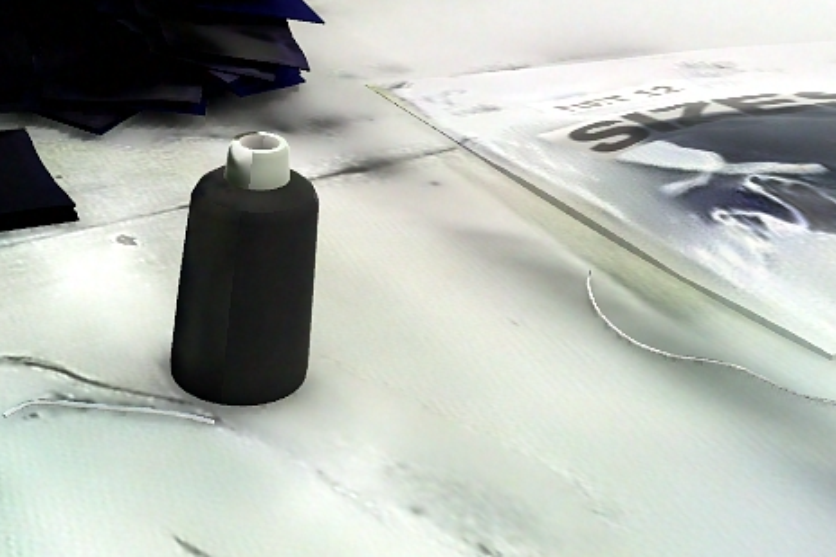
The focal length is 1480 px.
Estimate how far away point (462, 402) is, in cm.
65.9
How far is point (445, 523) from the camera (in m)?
0.577
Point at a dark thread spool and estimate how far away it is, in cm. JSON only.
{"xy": [247, 294], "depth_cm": 62.0}
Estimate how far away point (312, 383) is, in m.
0.664
